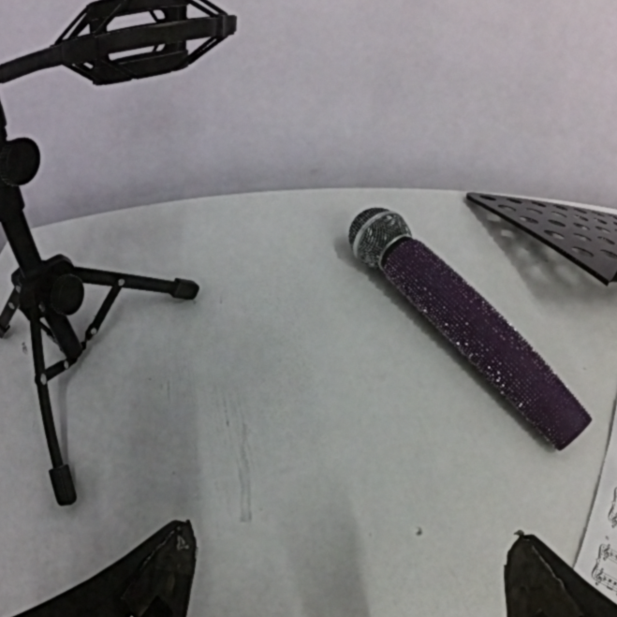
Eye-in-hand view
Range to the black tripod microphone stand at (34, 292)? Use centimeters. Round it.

approximately 18 centimeters

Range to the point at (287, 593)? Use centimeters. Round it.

approximately 15 centimeters

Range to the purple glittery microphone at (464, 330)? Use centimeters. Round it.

approximately 24 centimeters

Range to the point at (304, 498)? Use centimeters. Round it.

approximately 19 centimeters

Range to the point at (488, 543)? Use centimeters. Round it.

approximately 17 centimeters

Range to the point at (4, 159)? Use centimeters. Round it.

approximately 13 centimeters

